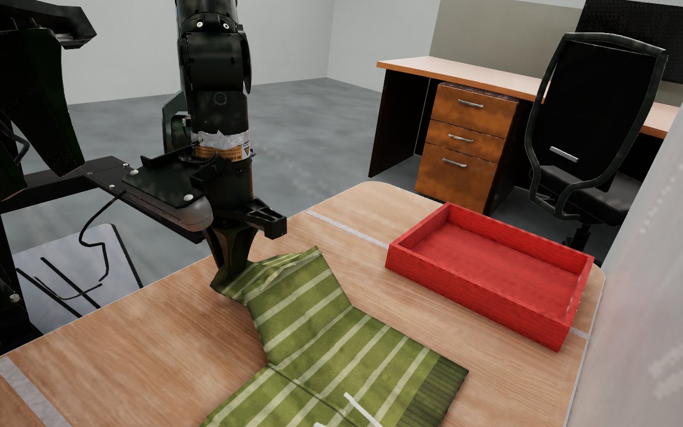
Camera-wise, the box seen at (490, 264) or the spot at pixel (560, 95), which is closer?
The box seen at (490, 264)
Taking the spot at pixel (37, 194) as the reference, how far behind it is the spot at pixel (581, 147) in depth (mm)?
887mm
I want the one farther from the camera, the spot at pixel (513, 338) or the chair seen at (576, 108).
The chair seen at (576, 108)
